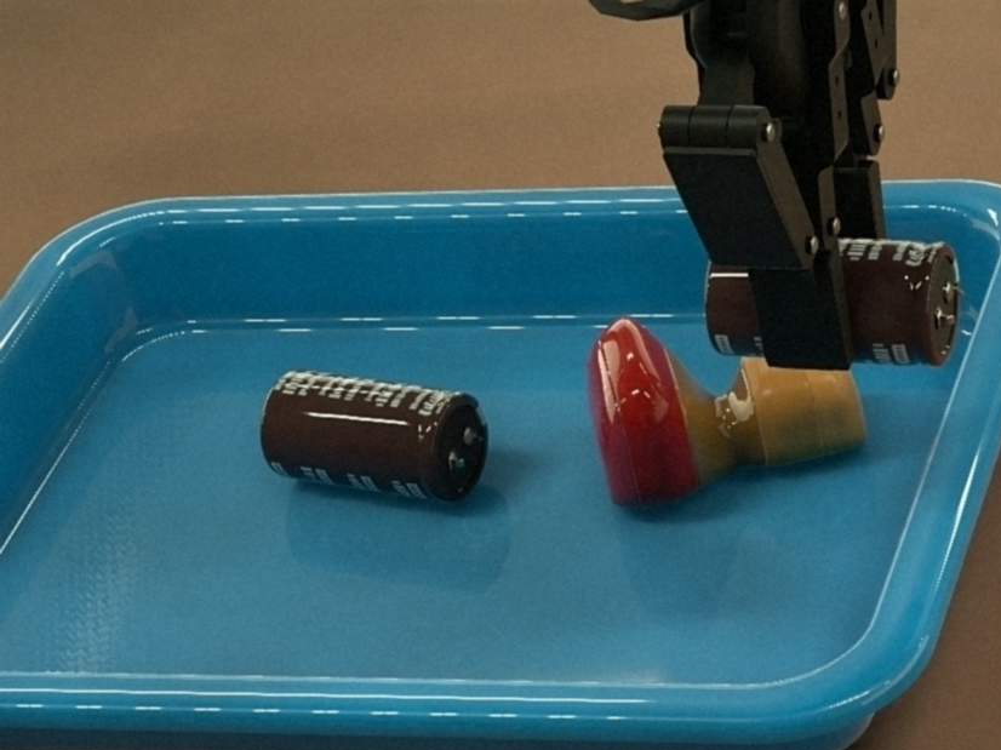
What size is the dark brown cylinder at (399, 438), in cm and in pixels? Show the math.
True size: about 6.7 cm
Opposite edges: (261, 418), (486, 452)
Size in pixels = sqrt((486 - 261)^2 + (452 - 418)^2) = 228 px
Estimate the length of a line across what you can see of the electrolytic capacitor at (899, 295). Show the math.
True size: about 3.2 cm
Opposite edges: (897, 365), (902, 240)
Size in pixels = sqrt((902 - 897)^2 + (365 - 240)^2) = 125 px
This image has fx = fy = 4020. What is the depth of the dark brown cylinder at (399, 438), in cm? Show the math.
Distance = focal length * true size / size in pixels = 4020 * 6.7 / 228 = 118.1 cm
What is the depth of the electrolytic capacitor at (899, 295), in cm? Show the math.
Distance = focal length * true size / size in pixels = 4020 * 3.2 / 125 = 102.9 cm
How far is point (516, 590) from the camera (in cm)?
113.7
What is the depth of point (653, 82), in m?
1.378
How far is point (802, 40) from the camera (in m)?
0.983
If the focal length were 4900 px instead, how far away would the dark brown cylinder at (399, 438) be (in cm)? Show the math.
Distance = focal length * true size / size in pixels = 4900 * 6.7 / 228 = 144.0 cm
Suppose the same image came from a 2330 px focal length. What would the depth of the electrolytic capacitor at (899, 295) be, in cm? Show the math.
Distance = focal length * true size / size in pixels = 2330 * 3.2 / 125 = 59.6 cm
